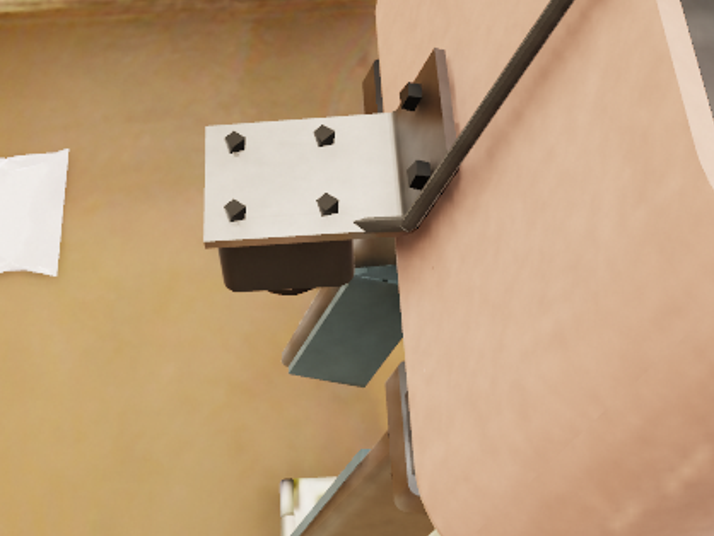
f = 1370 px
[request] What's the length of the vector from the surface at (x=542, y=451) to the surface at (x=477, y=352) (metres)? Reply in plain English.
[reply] Going straight from the surface at (x=542, y=451) to the surface at (x=477, y=352) covers 0.021 meters.
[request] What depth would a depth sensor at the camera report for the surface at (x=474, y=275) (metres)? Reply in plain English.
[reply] The surface at (x=474, y=275) is at a depth of 0.213 meters.
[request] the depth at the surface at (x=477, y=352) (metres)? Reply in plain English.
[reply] From the lens, the surface at (x=477, y=352) is about 0.206 meters away.
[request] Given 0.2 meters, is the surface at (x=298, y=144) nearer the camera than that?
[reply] No.
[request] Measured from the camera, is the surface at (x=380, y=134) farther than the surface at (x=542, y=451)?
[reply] Yes.
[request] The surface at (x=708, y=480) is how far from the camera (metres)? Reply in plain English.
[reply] The distance from the camera to the surface at (x=708, y=480) comes out to 0.184 meters.
